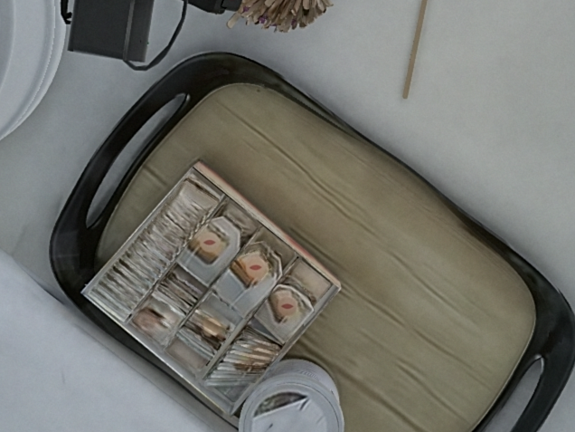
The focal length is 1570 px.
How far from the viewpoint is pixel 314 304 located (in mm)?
1382

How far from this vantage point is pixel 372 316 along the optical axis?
1435 mm

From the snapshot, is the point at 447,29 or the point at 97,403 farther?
the point at 447,29

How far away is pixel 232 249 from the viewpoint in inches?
53.85

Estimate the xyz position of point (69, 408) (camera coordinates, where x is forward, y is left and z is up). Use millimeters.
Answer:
(1188, 164, -144)

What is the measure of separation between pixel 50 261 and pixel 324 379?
0.265m

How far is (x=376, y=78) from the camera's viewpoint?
4.636 ft

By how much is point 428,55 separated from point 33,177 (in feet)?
1.232

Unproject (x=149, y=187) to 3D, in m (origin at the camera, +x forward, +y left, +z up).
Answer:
(1.427, 0.125, 0.026)

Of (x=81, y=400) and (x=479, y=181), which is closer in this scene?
(x=81, y=400)

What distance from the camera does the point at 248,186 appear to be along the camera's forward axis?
142.4 centimetres

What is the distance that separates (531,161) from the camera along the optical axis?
4.651 feet

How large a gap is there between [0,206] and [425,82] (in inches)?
15.88

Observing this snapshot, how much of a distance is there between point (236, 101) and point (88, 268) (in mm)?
203

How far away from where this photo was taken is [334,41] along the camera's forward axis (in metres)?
1.410

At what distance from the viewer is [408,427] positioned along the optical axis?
144.7 cm

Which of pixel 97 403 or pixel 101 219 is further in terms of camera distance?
pixel 101 219
